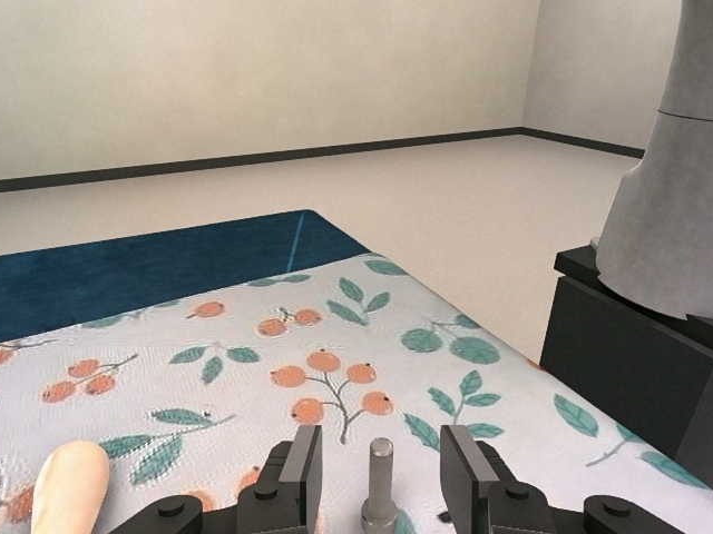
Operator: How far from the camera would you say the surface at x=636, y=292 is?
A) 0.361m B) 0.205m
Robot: A
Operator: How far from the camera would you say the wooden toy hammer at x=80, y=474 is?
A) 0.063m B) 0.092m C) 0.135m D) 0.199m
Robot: D
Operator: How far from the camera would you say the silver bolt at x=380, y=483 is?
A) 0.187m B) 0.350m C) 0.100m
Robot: A
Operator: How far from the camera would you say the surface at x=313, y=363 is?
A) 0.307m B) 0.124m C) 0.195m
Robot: A
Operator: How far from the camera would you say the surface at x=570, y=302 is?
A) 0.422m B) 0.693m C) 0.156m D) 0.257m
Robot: A
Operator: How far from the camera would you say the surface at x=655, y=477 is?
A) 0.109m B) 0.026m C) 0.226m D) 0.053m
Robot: C
